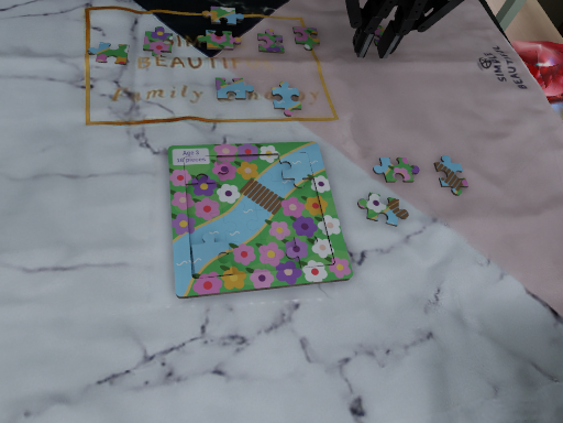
Q: Give me the depth of the flower puzzle board seen at <244, 213>. In cm, please.
A: 37.3 cm
Q: Please determine how far apart pixel <435, 91> and the flower puzzle board seen at <244, 213> are. In cm, please.
A: 29.3 cm
Q: When you look at this picture and think about how far things are from the camera, which would you say is nearer, pixel <435, 91> or pixel <492, 266>?
A: pixel <492, 266>
Q: depth from camera for pixel <534, 237>
In cm, please.
A: 41.6 cm
Q: Based on this photo, what's the distance between pixel <124, 120> and pixel <534, 237> (cm)?
A: 42.1 cm
